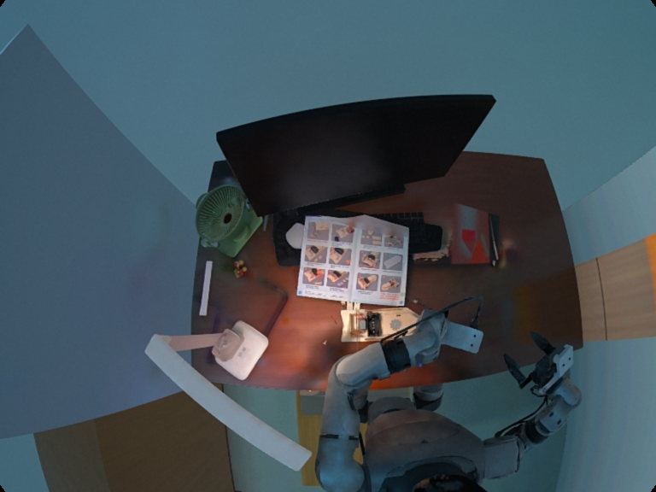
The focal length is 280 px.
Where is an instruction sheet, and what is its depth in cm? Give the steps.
Location: (348, 264)
Opposite edges: (301, 253), (407, 262)
Span in pixels = √((407 - 301)² + (262 - 253)²) = 106 px
True span ≈ 28.2 cm
Depth = focal length · true span / span in pixels = 280 · 28.2 / 106 = 74.5 cm
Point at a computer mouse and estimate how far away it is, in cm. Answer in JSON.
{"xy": [295, 239], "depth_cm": 72.7}
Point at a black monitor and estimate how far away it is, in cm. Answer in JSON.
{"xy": [355, 140], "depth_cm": 48.0}
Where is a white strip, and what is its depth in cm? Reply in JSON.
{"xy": [205, 289], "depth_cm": 73.2}
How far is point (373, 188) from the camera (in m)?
0.690
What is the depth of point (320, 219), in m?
0.728
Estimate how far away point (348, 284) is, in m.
0.715
